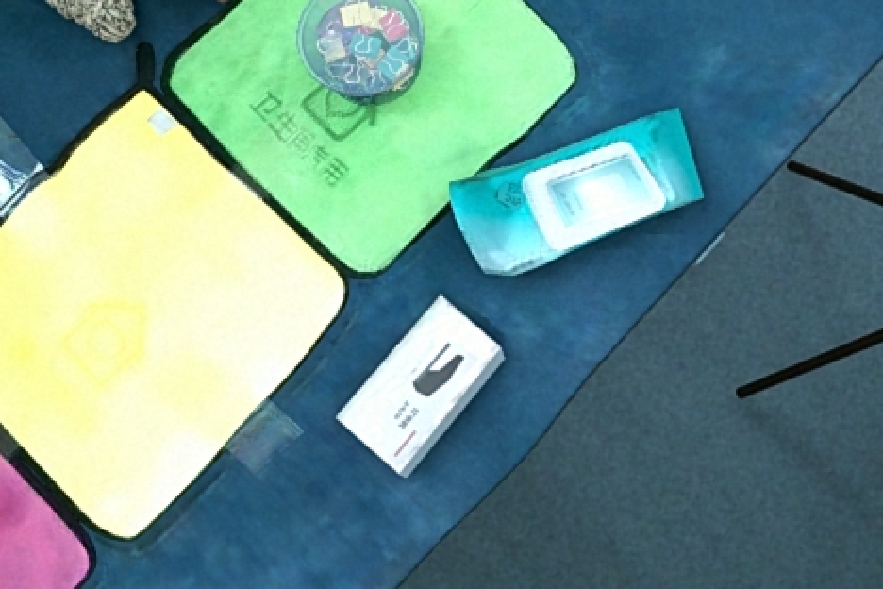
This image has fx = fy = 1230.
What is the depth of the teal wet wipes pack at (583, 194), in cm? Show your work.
Physical size ≈ 21.3 cm
Edge pixels: (462, 234), (692, 158)
Size in pixels = √((692 - 462)² + (234 - 158)²) = 242 px
Distance = focal length × physical size / size in pixels = 1230 × 21.3 / 242 = 108.3 cm
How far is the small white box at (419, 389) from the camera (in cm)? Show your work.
Physical size ≈ 12.8 cm
Edge pixels: (369, 449), (475, 326)
Size in pixels = √((475 - 369)² + (449 - 326)²) = 162 px
Distance = focal length × physical size / size in pixels = 1230 × 12.8 / 162 = 97.2 cm
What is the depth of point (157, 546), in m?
1.02
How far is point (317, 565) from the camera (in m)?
1.02
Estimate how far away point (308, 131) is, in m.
1.12
